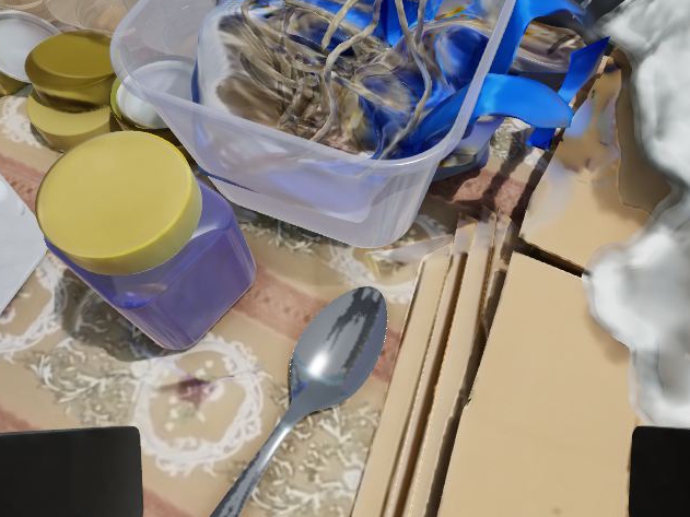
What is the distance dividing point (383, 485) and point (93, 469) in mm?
185

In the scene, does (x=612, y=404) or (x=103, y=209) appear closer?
(x=103, y=209)

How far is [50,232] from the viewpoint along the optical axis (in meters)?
0.190

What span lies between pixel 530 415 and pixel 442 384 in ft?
0.137

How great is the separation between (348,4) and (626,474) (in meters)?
0.239

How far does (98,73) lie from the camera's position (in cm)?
30.0

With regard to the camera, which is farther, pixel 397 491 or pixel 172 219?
pixel 397 491

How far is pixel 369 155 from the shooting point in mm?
268

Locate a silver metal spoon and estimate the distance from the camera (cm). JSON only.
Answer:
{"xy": [347, 343], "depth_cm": 25.4}

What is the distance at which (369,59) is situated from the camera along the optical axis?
288 millimetres

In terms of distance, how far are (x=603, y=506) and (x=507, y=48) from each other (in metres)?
0.202

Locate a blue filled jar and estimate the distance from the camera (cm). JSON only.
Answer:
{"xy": [186, 300], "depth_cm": 22.2}

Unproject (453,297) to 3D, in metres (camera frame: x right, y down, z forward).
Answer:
(0.056, 0.020, 0.261)

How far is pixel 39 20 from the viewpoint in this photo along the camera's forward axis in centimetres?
33.9

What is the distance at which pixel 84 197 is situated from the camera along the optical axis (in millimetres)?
196

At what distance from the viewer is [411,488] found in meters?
0.222

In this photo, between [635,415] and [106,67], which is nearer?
[635,415]

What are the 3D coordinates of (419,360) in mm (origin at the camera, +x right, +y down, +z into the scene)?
(37, 50, 249)

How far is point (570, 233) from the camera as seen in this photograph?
0.248 metres
